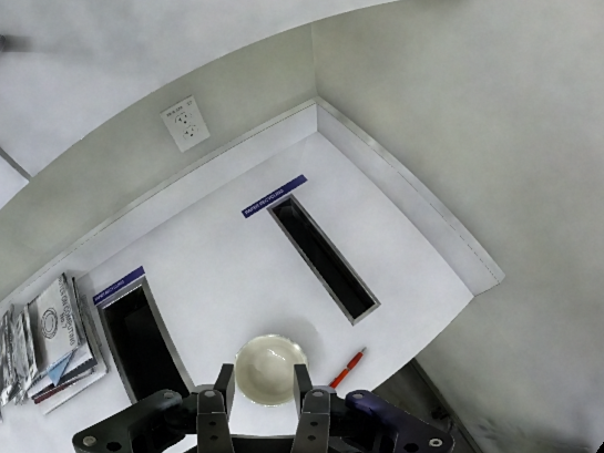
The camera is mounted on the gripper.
Q1. what in-plane offset gets the end effector aligned with pixel <444, 22> in the wrist cam view
A1. It needs 9.3 in right and 14.2 in up.

Q2. Estimate depth: pixel <385, 336>.
A2. Around 18.4 in.

Q3. 1 in forward along the gripper axis — would that still leave it short of pixel <444, 22>?
A3. Yes

Q4. With 5 in more along my pointing direction, would I still be short of pixel <368, 340>?
A4. Yes

